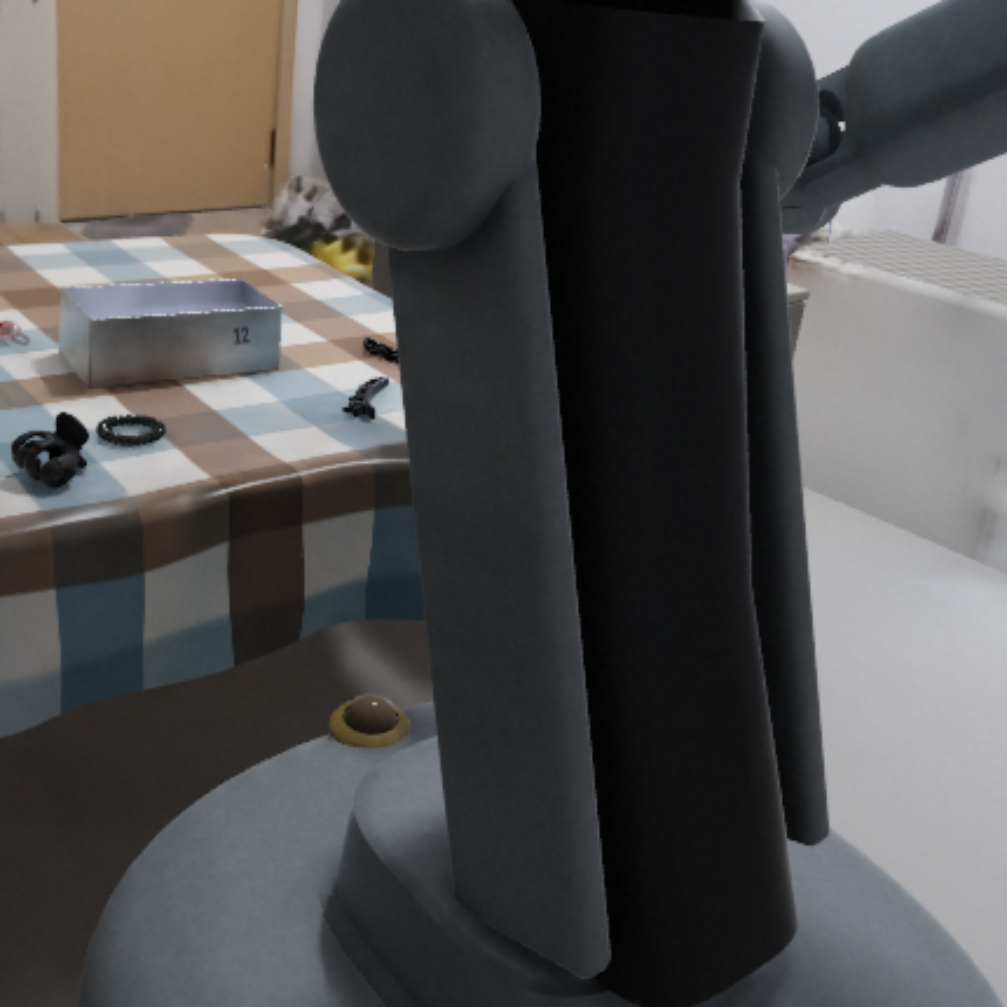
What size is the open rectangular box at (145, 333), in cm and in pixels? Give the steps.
Actual span ≈ 20.5 cm
Edge pixels: (58, 338), (280, 327)
Span in the image = √((280 − 58)² + (338 − 327)²) = 222 px
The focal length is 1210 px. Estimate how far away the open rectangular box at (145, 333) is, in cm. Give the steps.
Distance from the camera = focal length × actual span / span in the image = 1210 × 20.5 / 222 = 111.7 cm
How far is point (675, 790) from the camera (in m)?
0.635
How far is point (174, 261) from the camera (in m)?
1.500
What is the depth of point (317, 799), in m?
0.860
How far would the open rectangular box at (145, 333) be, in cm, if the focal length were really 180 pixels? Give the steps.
Distance from the camera = focal length × actual span / span in the image = 180 × 20.5 / 222 = 16.6 cm
